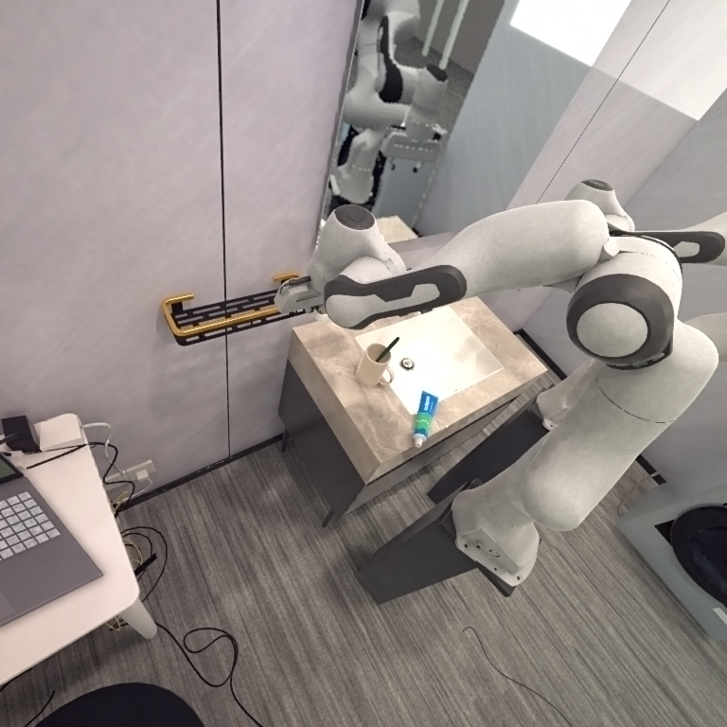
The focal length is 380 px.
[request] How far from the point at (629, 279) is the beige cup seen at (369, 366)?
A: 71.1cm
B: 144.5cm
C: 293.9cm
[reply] A
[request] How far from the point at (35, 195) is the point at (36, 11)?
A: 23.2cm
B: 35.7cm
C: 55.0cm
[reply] A
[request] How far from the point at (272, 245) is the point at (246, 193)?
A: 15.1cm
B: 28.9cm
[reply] A
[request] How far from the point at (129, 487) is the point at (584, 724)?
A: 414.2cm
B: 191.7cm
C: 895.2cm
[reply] B
